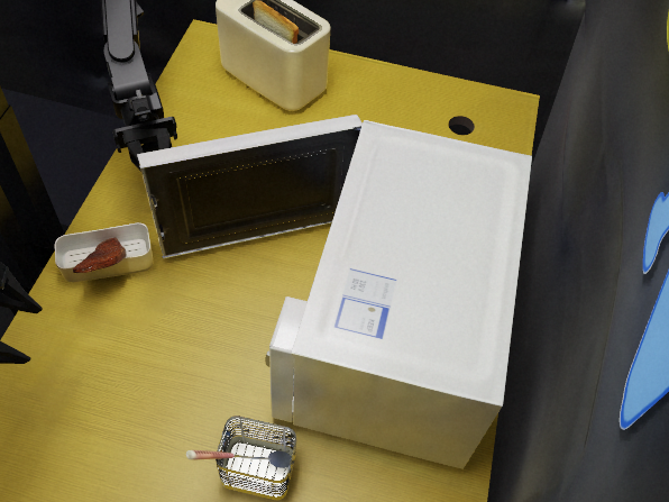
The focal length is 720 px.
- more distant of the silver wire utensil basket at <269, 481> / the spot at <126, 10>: The spot at <126, 10>
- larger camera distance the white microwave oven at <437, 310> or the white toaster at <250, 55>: The white toaster
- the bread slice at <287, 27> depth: 1.36 m
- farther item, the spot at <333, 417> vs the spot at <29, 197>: The spot at <29, 197>
